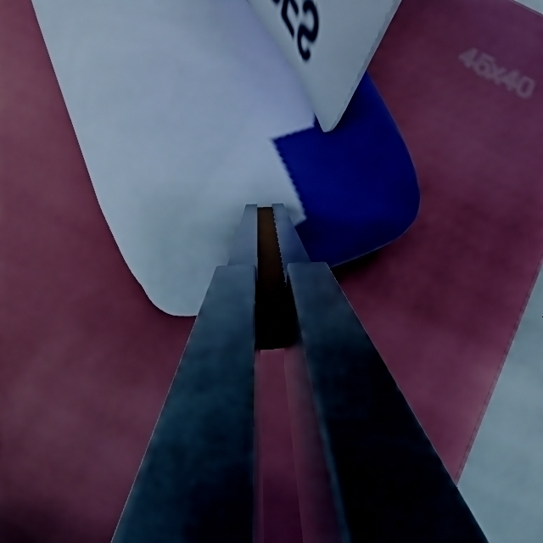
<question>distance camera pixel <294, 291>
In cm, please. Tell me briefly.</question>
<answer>Maybe 3.1 cm.</answer>
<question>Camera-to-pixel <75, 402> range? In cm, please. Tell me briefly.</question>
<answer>Close to 10.7 cm.</answer>
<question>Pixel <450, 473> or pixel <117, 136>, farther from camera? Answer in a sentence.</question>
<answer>That's pixel <450, 473>.</answer>
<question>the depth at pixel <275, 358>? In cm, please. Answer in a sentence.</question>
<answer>That's 11.2 cm.</answer>
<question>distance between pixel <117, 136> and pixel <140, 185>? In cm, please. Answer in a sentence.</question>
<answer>It's about 1.9 cm.</answer>
